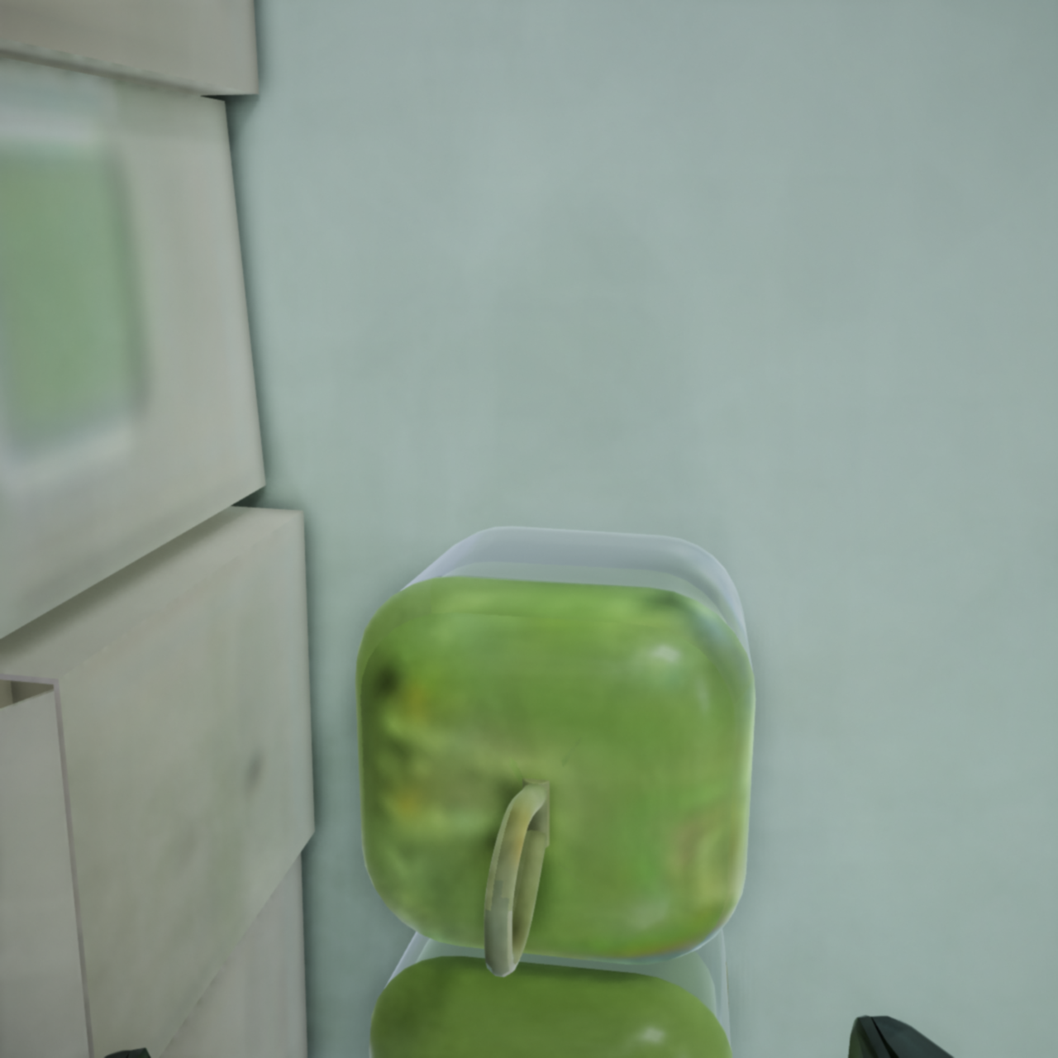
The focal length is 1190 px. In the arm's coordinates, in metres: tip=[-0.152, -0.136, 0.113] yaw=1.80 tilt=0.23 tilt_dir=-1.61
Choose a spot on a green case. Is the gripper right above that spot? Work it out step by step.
Green case: at (556, 795)
Going straight down, the gripper lands at: (573, 840)
Offset right in the picture ~ -0.002 m
Offset up in the picture ~ 0.006 m
Picture right, in the arm's axes = (cos(yaw), sin(yaw)) = (cos(1.80), sin(1.80)) = (-0.227, 0.974)
Picture up, in the arm's axes = (-sin(yaw), cos(yaw)) = (-0.974, -0.227)
Move = offset right * picture right + offset up * picture up = -0.002 * (-0.227, 0.974) + 0.006 * (-0.974, -0.227) = (-0.005, -0.003) m
Goal = tip + move = (-0.152, -0.136) + (-0.005, -0.003) = (-0.157, -0.139) m
Length of the move = sqrt((-0.005)**2 + (-0.003)**2) = 0.006 m
Lined up (within 0.02 m)? 0.006 < 0.02, so yes
